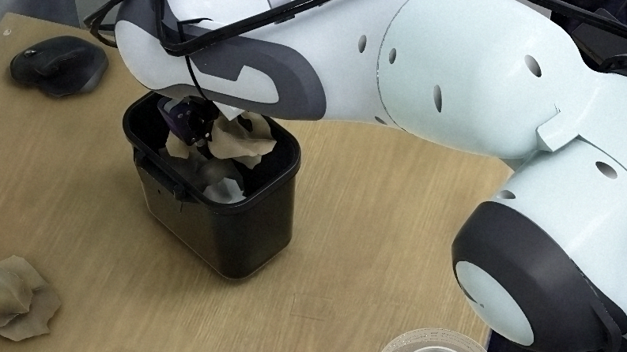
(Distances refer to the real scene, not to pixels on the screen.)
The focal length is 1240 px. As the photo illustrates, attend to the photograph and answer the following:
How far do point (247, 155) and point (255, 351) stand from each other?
8.83 inches

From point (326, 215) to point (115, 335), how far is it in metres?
0.287

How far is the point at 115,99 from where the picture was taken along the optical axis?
5.217 feet

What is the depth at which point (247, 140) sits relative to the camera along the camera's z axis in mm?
1328

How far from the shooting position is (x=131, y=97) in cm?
159.3

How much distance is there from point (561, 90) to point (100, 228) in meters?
0.814

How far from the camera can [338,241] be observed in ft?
4.762

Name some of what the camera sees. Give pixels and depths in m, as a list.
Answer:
- black computer mouse (44, 61): 1.570 m
- crumpled paper (17, 295): 1.340 m
- large tape roll (431, 347): 1.327 m

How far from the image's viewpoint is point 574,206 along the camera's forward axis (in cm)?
74.1

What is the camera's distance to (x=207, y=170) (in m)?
1.415

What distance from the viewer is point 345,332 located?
1374 millimetres

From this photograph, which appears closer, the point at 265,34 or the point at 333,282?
the point at 265,34

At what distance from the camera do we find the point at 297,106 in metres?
0.879

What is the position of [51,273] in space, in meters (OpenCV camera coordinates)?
(-0.301, 0.112, 1.422)

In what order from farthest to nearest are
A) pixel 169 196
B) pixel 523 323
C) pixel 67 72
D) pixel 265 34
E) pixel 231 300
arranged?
pixel 67 72 > pixel 231 300 > pixel 169 196 > pixel 265 34 > pixel 523 323

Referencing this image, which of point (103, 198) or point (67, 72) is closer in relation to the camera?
point (103, 198)

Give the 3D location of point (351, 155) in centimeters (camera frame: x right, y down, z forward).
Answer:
(4.7, -2.5, 153.2)

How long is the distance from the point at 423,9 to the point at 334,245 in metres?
0.671
